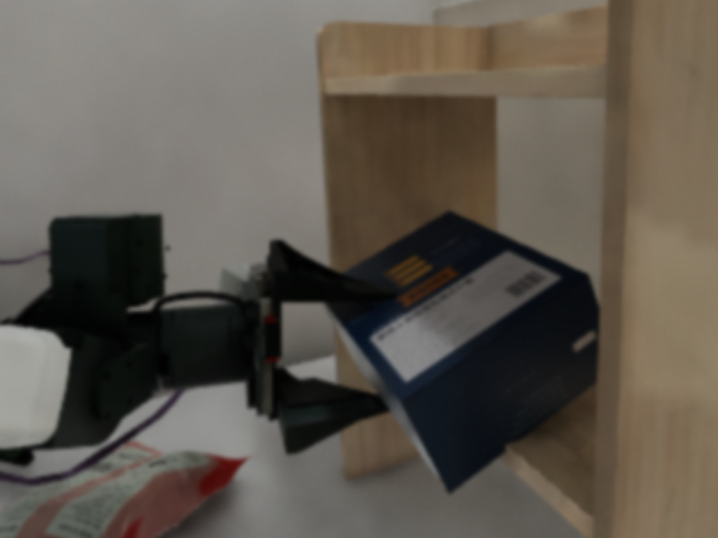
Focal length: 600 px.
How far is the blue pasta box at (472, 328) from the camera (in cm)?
37.5
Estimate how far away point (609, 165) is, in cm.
25.6
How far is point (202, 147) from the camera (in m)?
0.869
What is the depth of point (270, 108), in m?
0.910
